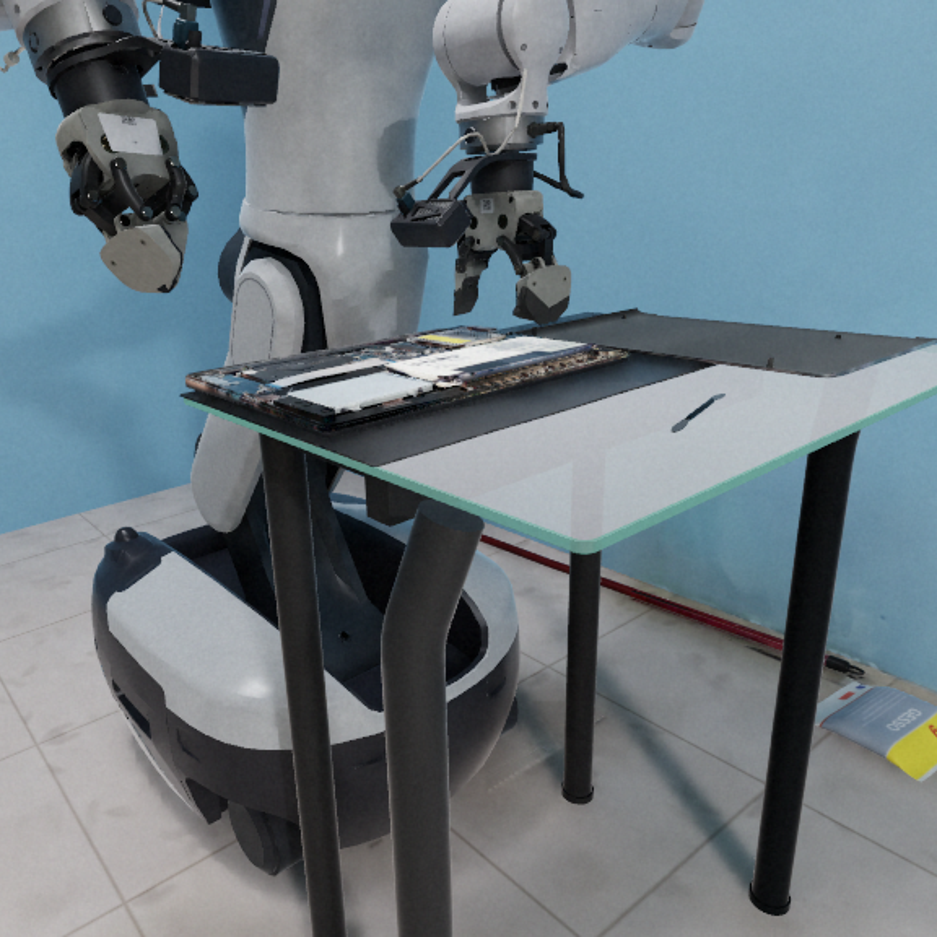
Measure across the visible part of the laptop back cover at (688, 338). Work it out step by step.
Actual size ≈ 37.5 cm
Edges: (536, 326), (897, 356)
Apparent size = √((897 − 536)² + (356 − 326)²) = 362 px
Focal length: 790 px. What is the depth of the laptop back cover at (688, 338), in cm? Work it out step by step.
Distance from the camera = focal length × actual size ÷ apparent size = 790 × 37.5 ÷ 362 = 81.8 cm
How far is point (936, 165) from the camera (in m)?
1.264
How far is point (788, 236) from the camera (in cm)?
146.8
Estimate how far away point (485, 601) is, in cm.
121.8
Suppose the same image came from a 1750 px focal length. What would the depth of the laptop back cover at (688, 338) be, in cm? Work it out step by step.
Distance from the camera = focal length × actual size ÷ apparent size = 1750 × 37.5 ÷ 362 = 181.3 cm
